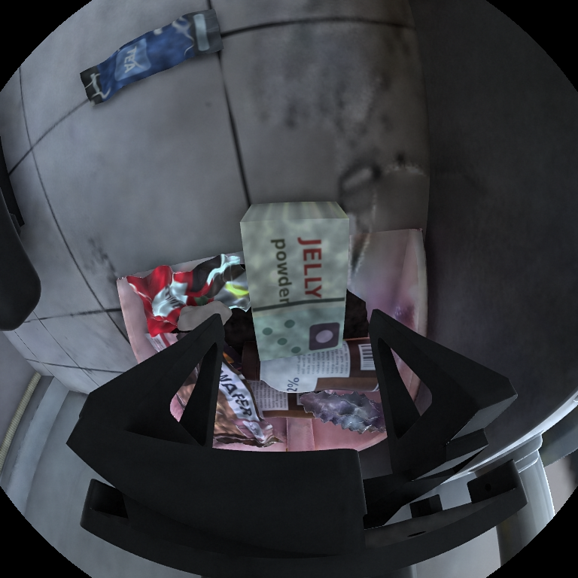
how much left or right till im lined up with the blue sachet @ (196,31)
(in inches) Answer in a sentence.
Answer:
Compared with the fingertips, the blue sachet @ (196,31) sits off to the side by 2.4 inches left.
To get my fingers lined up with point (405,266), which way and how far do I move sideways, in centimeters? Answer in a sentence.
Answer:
The TCP must translate sideways to align with point (405,266), by 9.3 centimeters right.
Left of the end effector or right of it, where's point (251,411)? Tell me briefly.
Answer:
To center on point (251,411), the arm must translate left.
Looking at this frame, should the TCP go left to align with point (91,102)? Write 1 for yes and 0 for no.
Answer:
1
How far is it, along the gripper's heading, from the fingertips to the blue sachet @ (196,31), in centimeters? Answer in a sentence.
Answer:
In the gripper's forward direction, the gap from the tips to the blue sachet @ (196,31) measures 6.6 centimeters.
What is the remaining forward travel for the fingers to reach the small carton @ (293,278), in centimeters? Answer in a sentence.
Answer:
The small carton @ (293,278) lies ahead of the gripper tips, along the gripper axis, by 3.3 centimeters.
